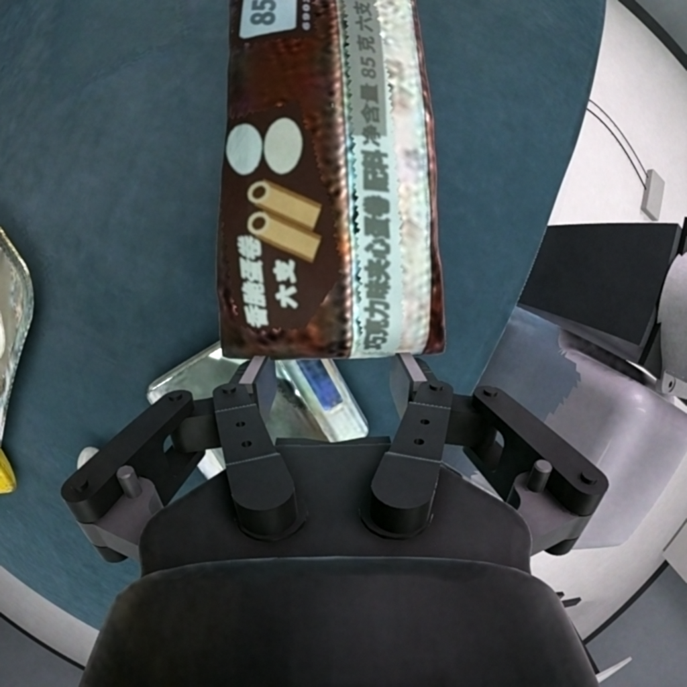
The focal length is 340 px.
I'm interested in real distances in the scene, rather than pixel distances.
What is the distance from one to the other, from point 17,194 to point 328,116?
285mm

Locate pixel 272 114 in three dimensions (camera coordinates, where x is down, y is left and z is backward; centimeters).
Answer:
(-8.8, 2.7, -10.6)

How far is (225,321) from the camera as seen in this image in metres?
0.138

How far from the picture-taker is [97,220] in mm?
187

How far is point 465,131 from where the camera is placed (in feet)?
0.604

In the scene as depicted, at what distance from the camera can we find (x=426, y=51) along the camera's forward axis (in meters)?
0.166

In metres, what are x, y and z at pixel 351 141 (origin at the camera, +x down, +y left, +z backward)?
(-0.075, -0.003, -0.110)

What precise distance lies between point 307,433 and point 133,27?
0.349 m

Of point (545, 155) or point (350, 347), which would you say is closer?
point (350, 347)

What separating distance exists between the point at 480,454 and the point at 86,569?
51.4 centimetres

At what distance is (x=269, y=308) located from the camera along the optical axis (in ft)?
0.424

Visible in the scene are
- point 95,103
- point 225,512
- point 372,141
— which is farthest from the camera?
point 95,103

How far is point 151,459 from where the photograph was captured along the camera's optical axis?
8.1cm

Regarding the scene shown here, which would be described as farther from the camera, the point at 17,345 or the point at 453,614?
the point at 17,345

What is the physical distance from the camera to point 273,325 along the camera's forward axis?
0.431ft

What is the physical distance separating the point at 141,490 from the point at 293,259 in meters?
0.094

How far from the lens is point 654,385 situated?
308mm

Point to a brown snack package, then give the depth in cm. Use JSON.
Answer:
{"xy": [302, 280], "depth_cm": 12.6}
